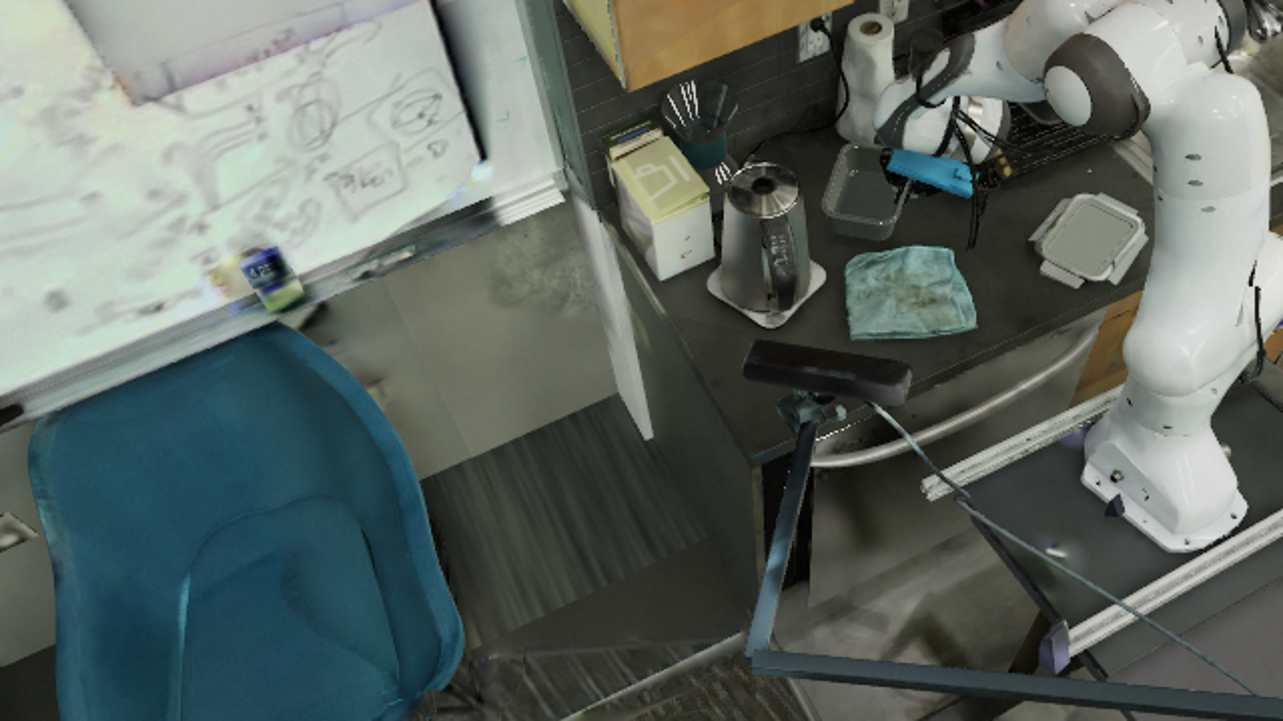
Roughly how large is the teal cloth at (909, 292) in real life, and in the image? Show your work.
Physical size ≈ 20.5 cm
Edges: (846, 297), (968, 289)
Size in pixels = √((968 - 846)² + (297 - 289)²) = 122 px
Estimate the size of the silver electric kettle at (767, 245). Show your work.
Physical size ≈ 25.2 cm
Edges: (764, 312), (771, 162)
Size in pixels = √((771 - 764)² + (312 - 162)²) = 150 px
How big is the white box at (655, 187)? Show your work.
Physical size ≈ 23.7 cm
Edges: (634, 142), (692, 265)
Size in pixels = √((692 - 634)² + (265 - 142)²) = 136 px
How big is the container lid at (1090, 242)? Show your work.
Physical size ≈ 15.7 cm
Edges: (1050, 216), (1128, 268)
Size in pixels = √((1128 - 1050)² + (268 - 216)²) = 94 px
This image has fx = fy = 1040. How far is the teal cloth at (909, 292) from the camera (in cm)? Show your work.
Depth = focal length × physical size / size in pixels = 1040 × 20.5 / 122 = 174.8 cm
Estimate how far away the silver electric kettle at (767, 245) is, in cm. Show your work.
Depth = focal length × physical size / size in pixels = 1040 × 25.2 / 150 = 174.7 cm
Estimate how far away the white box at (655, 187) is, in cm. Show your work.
Depth = focal length × physical size / size in pixels = 1040 × 23.7 / 136 = 181.2 cm
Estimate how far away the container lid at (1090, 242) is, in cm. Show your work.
Depth = focal length × physical size / size in pixels = 1040 × 15.7 / 94 = 173.7 cm
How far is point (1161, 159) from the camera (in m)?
1.090
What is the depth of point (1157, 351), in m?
1.160
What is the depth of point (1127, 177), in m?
1.851
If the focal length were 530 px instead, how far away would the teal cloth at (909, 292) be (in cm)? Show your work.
Depth = focal length × physical size / size in pixels = 530 × 20.5 / 122 = 89.1 cm
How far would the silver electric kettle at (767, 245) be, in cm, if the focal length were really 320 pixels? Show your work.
Depth = focal length × physical size / size in pixels = 320 × 25.2 / 150 = 53.8 cm
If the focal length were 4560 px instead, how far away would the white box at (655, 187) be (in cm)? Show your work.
Depth = focal length × physical size / size in pixels = 4560 × 23.7 / 136 = 794.6 cm
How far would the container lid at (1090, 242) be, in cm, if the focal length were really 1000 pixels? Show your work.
Depth = focal length × physical size / size in pixels = 1000 × 15.7 / 94 = 167.0 cm
